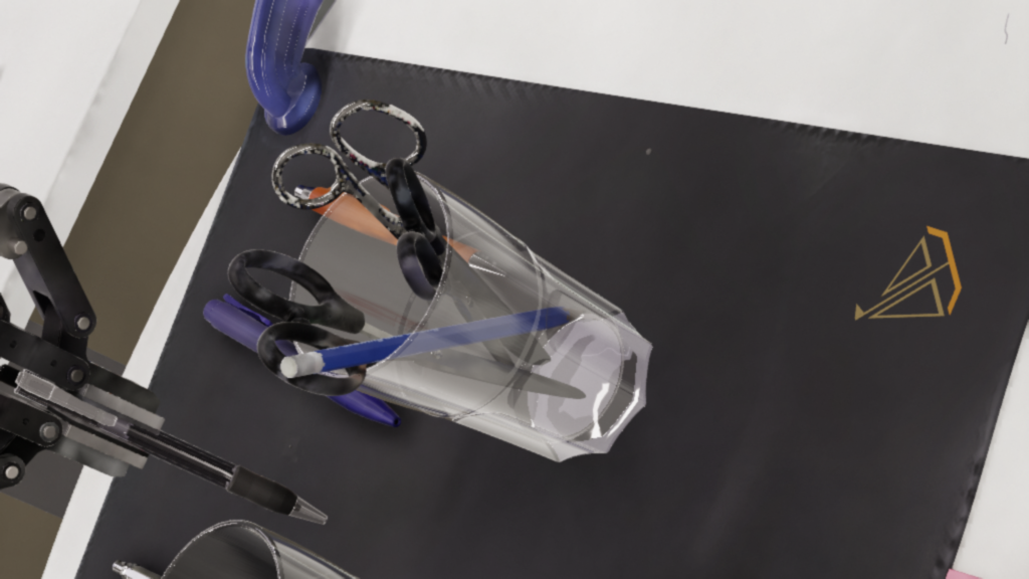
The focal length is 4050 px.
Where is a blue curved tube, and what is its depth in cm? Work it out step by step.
Position in the image: (275, 82)
Opposite edges: (245, 66), (315, 68)
Apparent size = √((315 - 245)² + (68 - 66)²) = 70 px
Actual size ≈ 2.9 cm
Depth = focal length · actual size / apparent size = 4050 · 2.9 / 70 = 167.8 cm
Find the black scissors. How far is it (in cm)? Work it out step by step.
Position in the image: (292, 316)
Opposite edges: (229, 266), (363, 380)
Apparent size = √((363 - 229)² + (380 - 266)²) = 176 px
Actual size ≈ 6.0 cm
Depth = focal length · actual size / apparent size = 4050 · 6.0 / 176 = 138.1 cm
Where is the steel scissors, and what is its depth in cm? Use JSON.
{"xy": [352, 185], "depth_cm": 140.5}
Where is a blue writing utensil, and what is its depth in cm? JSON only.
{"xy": [349, 358], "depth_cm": 136.4}
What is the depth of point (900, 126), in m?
1.426
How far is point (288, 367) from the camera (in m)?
1.342
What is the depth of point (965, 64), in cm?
141.6
